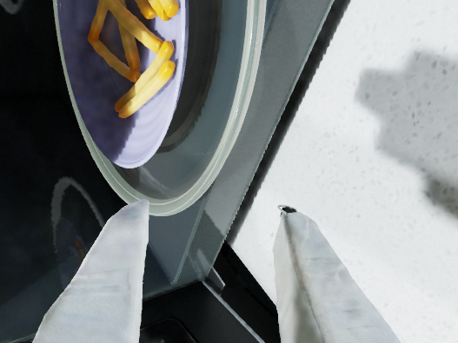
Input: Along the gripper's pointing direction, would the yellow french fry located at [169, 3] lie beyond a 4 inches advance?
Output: yes
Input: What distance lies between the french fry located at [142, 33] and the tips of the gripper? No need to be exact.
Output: 7 inches
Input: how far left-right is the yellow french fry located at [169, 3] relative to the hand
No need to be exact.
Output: 1 inch left
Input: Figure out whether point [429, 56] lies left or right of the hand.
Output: right
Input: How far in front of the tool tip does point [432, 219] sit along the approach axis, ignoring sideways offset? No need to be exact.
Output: 3 inches
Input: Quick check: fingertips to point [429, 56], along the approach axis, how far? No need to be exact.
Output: 4 inches
